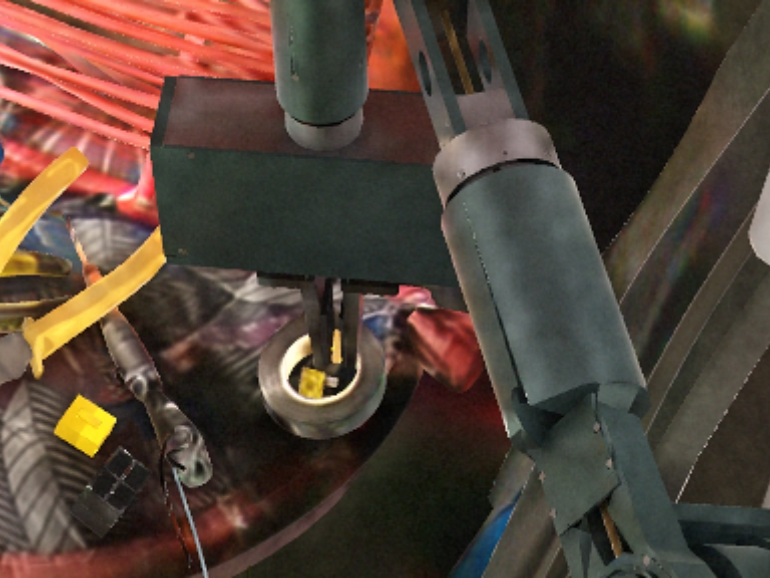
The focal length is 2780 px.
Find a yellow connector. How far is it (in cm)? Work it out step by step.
Pixel: (87, 422)
Opposite edges: (66, 413), (105, 439)
Size in the image = sqrt((105 - 66)**2 + (439 - 413)**2) = 47 px
Real size ~ 2.3 cm
Distance from the camera = focal length * real size / size in the image = 2780 * 2.3 / 47 = 136.0 cm
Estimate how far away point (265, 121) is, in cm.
122.7
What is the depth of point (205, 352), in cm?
140.0
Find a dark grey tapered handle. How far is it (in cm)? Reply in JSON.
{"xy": [115, 326], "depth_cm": 138.3}
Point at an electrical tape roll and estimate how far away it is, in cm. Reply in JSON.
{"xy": [279, 392], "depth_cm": 136.6}
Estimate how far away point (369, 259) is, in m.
1.262
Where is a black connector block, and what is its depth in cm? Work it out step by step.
Pixel: (99, 512)
Opposite edges: (86, 525), (138, 460)
Size in the image = sqrt((138 - 86)**2 + (525 - 460)**2) = 83 px
Real size ~ 4.1 cm
Distance from the camera = focal length * real size / size in the image = 2780 * 4.1 / 83 = 137.3 cm
